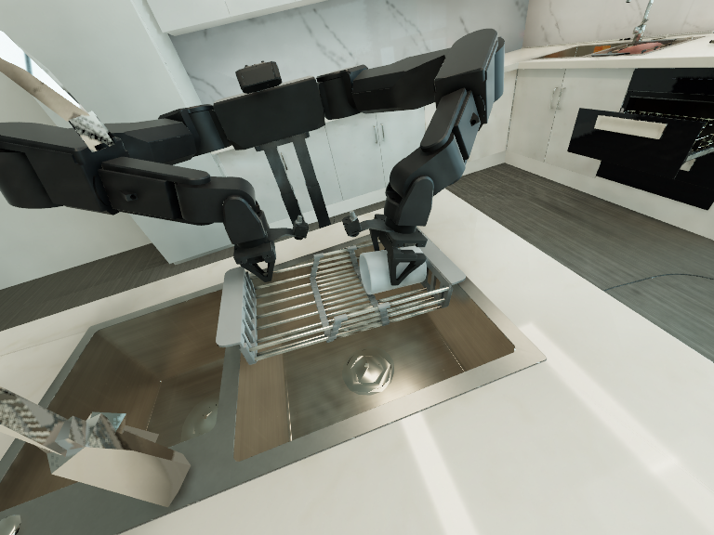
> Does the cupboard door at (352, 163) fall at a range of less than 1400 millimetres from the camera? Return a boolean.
false
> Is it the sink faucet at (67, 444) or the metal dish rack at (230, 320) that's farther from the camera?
the metal dish rack
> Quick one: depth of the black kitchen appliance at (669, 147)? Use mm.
1203 millimetres
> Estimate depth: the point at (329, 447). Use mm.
313 millimetres
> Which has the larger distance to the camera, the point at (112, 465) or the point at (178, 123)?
the point at (178, 123)
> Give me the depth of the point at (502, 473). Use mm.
267 millimetres
